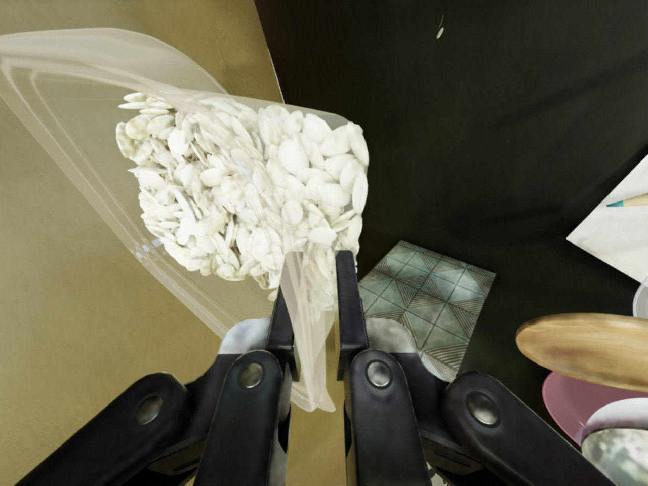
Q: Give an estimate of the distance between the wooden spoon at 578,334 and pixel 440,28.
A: Around 233 mm, point to point.
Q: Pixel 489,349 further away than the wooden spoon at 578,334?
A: yes
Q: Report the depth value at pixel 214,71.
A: It's about 255 mm away.
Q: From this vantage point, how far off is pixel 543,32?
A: Maybe 147 mm.
